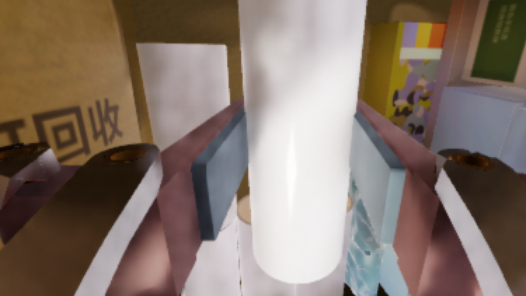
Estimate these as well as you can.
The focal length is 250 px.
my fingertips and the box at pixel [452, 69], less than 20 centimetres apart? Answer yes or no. yes
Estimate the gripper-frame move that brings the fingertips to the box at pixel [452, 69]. right 8.8 centimetres, then up 1.8 centimetres, then forward 4.9 centimetres
